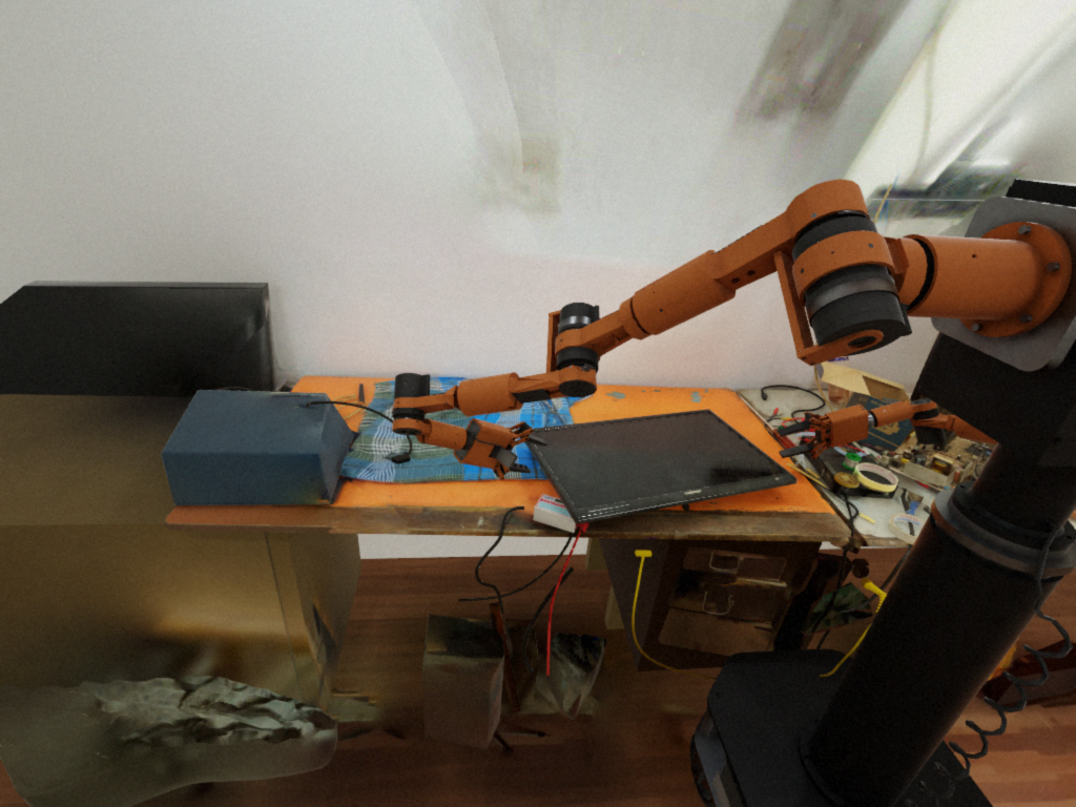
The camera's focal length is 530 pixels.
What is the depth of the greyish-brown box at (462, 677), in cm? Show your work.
Real size ≈ 32.6 cm
Edge pixels: (456, 743), (468, 619)
Size in pixels = √((468 - 456)² + (743 - 619)²) = 125 px
Distance from the camera = focal length × real size / size in pixels = 530 × 32.6 / 125 = 138.2 cm
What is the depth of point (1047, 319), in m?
0.52
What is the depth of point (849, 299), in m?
0.49
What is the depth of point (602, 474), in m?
1.15
